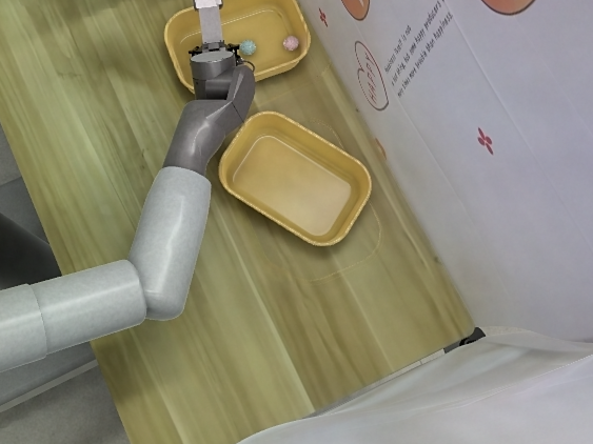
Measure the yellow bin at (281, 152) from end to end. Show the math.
True size ≈ 25.1 cm
Endpoints: (233, 138), (357, 216)
Size in pixels = √((357 − 233)² + (216 − 138)²) = 146 px
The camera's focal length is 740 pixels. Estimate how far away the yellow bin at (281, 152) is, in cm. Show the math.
Distance = focal length × true size ÷ size in pixels = 740 × 25.1 ÷ 146 = 127.2 cm
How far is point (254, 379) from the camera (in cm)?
123.1
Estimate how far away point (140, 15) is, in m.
1.41
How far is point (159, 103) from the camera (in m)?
1.36
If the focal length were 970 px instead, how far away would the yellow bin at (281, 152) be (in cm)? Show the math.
Distance = focal length × true size ÷ size in pixels = 970 × 25.1 ÷ 146 = 166.8 cm
